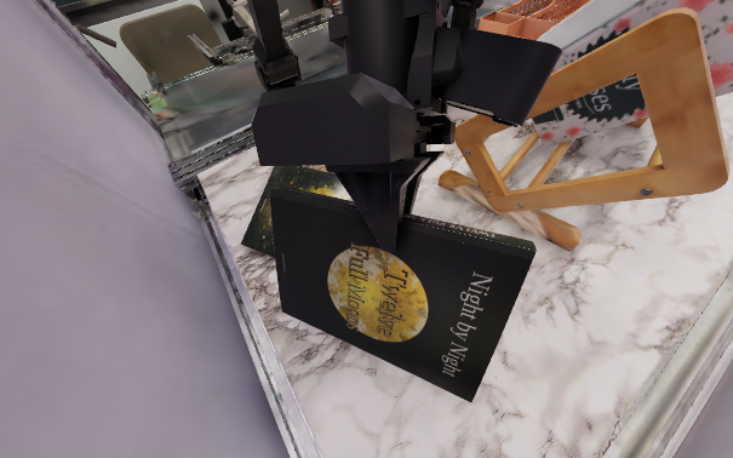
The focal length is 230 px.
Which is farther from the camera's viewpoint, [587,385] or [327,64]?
[327,64]

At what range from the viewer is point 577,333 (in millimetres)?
270

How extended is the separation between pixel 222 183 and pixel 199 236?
121mm

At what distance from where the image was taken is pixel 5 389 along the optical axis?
10.7cm

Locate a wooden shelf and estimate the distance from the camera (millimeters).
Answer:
[674, 87], 176 millimeters

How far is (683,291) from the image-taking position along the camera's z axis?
28.3cm

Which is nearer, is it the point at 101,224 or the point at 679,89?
the point at 679,89

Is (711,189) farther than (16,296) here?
Yes

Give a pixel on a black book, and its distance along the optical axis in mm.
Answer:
[451,272], 167 mm

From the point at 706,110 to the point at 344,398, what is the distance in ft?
1.307

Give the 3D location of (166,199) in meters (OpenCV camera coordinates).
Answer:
(-0.353, -0.052, 0.413)

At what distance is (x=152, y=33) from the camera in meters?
1.056

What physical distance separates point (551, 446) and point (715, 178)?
0.892 feet

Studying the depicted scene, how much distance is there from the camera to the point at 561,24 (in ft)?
1.213

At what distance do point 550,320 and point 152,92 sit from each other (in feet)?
3.957

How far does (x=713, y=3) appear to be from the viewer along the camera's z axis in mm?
225

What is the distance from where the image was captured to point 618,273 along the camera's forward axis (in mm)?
303

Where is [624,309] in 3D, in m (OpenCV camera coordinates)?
(0.308, 0.096, 0.279)

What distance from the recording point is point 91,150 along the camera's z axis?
0.298 meters
